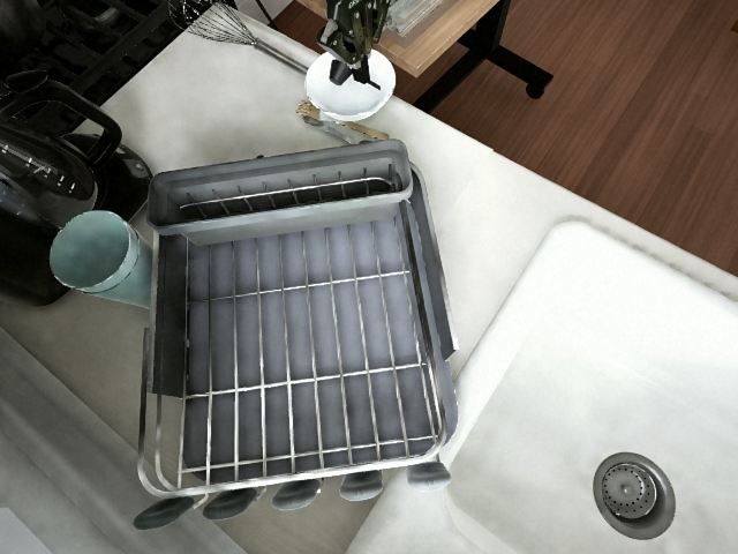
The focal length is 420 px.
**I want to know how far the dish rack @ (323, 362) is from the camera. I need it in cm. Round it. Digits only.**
50

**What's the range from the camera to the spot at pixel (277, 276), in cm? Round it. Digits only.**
54

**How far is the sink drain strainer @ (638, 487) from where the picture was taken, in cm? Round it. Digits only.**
66

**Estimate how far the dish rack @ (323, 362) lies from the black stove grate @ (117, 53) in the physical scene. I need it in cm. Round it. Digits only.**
61

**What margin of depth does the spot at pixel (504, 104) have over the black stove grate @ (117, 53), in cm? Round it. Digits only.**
107

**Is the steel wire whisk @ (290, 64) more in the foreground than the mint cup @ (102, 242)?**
nope

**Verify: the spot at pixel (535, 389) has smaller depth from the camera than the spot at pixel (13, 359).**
nope

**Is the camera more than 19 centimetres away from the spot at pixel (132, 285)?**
yep

